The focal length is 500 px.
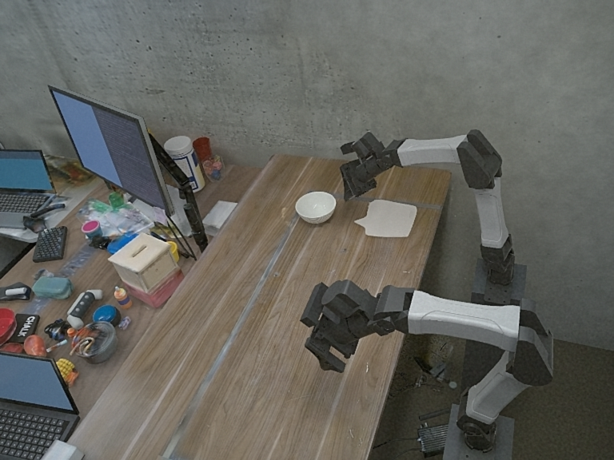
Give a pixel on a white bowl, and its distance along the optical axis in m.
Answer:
(313, 204), 1.803 m

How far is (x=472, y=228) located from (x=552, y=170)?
402 millimetres

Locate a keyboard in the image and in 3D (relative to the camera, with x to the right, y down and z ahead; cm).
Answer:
[56,237], at (-100.7, 3.0, 202.5)

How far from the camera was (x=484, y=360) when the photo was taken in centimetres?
164.3

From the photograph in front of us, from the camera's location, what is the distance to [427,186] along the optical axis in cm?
183.1

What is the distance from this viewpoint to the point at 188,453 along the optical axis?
1210mm

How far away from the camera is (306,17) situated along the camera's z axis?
1.696m

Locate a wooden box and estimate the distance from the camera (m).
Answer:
(149,268), 1.623 m

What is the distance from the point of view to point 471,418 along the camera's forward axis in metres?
1.030

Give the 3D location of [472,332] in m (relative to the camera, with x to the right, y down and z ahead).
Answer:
(0.283, 0.176, 0.862)

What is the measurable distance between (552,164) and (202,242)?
1.245 meters

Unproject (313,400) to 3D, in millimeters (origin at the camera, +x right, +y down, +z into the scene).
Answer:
(17, 428, 1266)

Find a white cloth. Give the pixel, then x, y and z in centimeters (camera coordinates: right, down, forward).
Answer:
(389,219), at (28.3, -3.7, 172.2)

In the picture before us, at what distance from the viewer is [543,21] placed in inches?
56.69

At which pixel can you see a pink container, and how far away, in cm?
(169,285), 169.7 cm

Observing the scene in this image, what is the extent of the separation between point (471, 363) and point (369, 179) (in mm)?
718

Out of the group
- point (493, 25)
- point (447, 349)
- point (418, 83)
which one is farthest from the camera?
point (447, 349)

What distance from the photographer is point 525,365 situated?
0.839 meters

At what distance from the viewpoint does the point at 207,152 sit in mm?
2191

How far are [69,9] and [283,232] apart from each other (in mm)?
1295

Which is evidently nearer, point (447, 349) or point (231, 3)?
point (231, 3)

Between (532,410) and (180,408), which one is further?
(532,410)
